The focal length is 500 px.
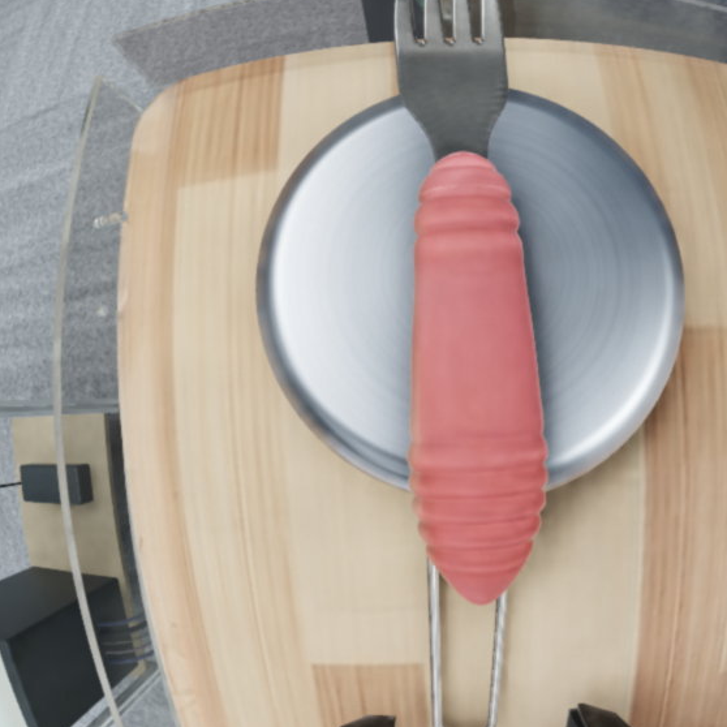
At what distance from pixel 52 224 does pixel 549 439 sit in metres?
1.036

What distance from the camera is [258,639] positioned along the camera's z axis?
121mm

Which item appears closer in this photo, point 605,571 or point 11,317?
point 605,571

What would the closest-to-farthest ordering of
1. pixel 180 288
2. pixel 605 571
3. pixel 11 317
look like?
pixel 605 571
pixel 180 288
pixel 11 317

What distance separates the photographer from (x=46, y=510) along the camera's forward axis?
0.702 metres

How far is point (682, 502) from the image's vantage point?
0.107 meters

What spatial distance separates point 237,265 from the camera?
0.128m

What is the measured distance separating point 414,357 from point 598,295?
1.52 inches

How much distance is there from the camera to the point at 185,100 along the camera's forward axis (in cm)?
13.5

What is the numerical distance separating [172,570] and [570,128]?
0.148 m

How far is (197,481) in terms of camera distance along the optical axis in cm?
12.6

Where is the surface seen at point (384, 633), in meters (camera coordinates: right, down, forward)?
(0.004, 0.070, 0.116)

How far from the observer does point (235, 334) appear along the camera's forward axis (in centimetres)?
12.7

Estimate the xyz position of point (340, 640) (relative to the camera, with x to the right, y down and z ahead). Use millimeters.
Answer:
(-8, 73, 118)

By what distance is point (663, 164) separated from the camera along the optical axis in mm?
114

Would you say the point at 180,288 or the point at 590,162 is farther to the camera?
the point at 180,288

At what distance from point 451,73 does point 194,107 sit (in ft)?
0.270

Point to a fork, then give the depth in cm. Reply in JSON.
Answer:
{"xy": [464, 213], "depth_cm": 7.8}
